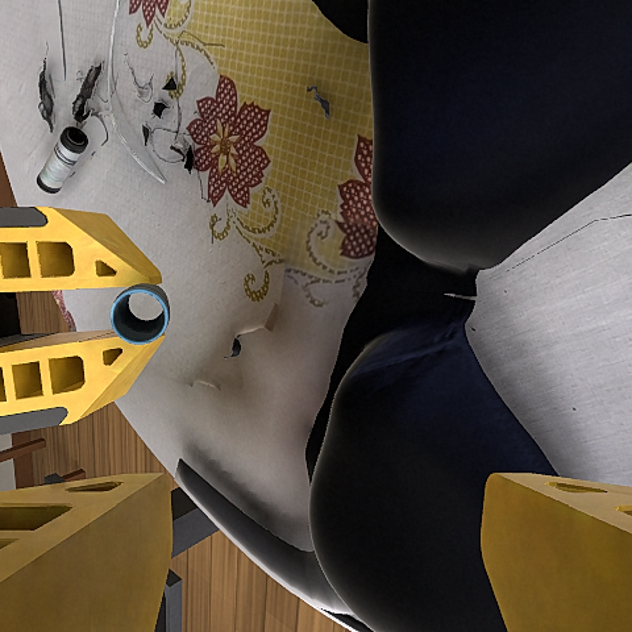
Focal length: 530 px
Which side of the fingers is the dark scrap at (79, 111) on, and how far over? left: 16 centimeters
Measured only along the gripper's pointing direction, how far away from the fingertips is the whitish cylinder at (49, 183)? around 36 centimeters
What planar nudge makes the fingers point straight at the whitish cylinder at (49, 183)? left: 19 centimeters; up: 4 centimeters
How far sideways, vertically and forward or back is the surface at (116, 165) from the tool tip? left: 13 centimeters; up: 5 centimeters; forward: 32 centimeters
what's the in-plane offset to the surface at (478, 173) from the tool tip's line right: 4 centimeters; up: 5 centimeters
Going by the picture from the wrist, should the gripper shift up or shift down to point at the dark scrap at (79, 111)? up
